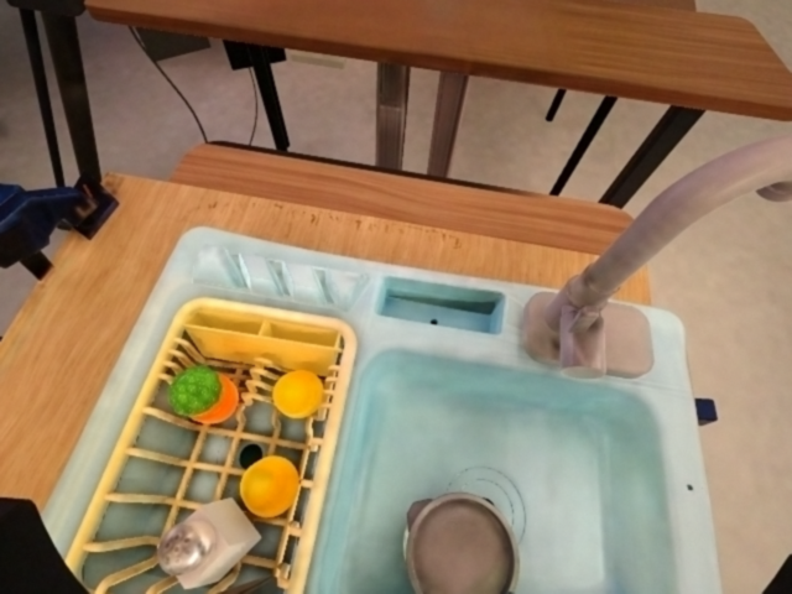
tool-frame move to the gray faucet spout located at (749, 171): 142 mm right, 135 mm up, 72 mm forward
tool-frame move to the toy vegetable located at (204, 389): 122 mm left, 6 mm up, 128 mm forward
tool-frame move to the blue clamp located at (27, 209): 318 mm left, 111 mm up, 243 mm forward
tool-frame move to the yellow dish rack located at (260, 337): 96 mm left, 29 mm up, 161 mm forward
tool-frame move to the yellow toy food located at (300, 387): 63 mm left, 4 mm up, 134 mm forward
